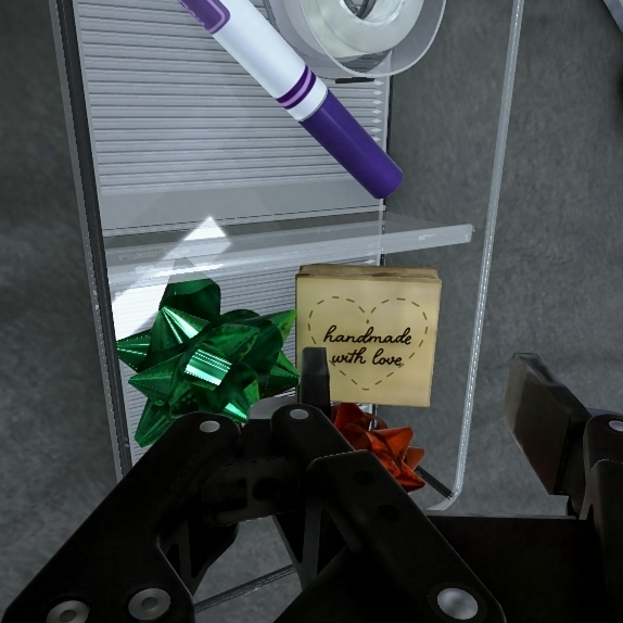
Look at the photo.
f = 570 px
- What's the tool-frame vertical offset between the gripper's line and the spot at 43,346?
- Up by 0.1 centimetres
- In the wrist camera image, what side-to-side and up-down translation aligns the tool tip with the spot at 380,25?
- Left by 1.0 centimetres, up by 9.8 centimetres
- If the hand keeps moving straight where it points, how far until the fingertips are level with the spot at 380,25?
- About 5.0 centimetres
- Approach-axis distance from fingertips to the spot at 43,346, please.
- About 1.7 centimetres
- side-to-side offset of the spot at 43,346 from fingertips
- Left by 11.9 centimetres
